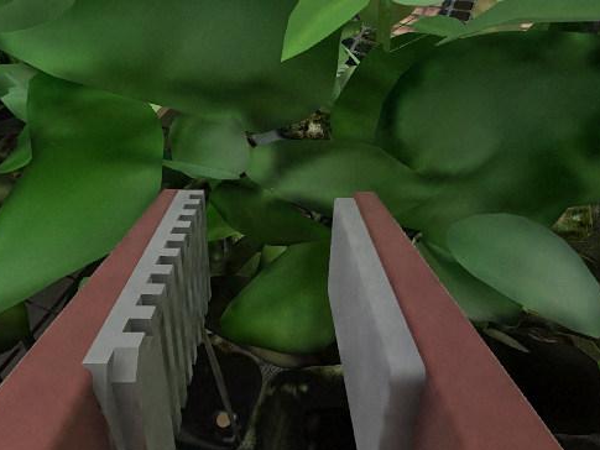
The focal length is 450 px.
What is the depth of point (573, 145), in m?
0.094
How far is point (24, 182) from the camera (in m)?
0.082
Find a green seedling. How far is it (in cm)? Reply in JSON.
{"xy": [483, 246], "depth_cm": 7.1}
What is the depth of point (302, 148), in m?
0.093
